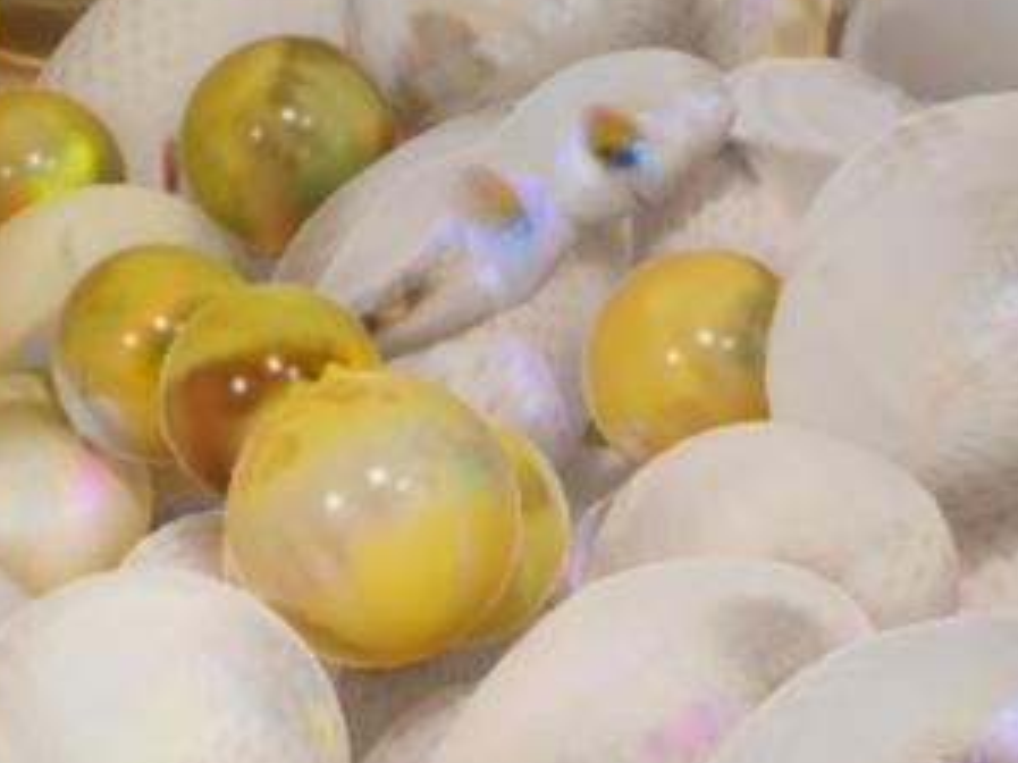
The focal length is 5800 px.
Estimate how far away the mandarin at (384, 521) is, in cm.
121.5
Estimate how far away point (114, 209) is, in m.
1.358
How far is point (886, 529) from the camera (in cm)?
123.4
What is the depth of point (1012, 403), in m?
1.248
